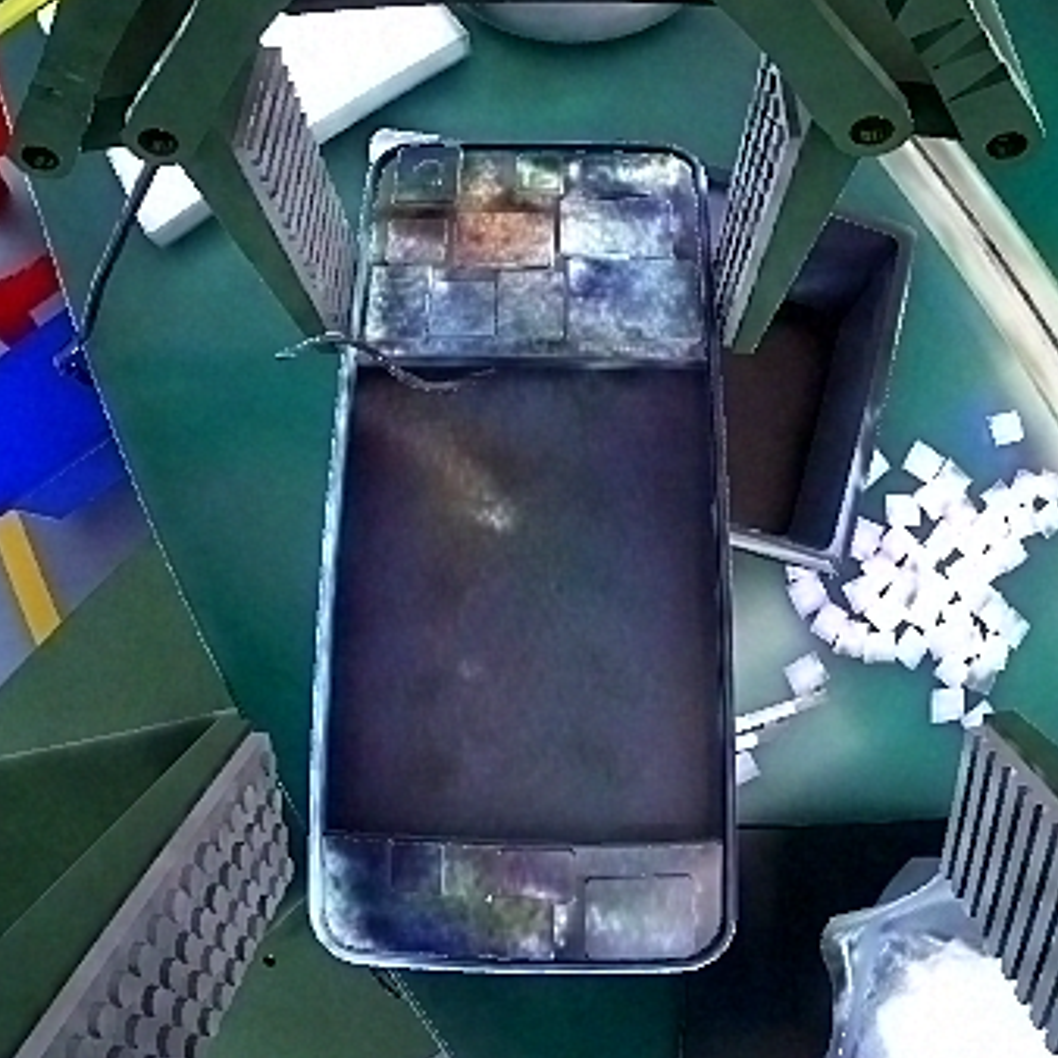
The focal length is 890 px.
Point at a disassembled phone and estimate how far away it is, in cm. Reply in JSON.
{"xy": [458, 486], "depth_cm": 16.7}
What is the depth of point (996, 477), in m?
0.329
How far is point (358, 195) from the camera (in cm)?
35.5
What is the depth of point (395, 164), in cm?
18.9
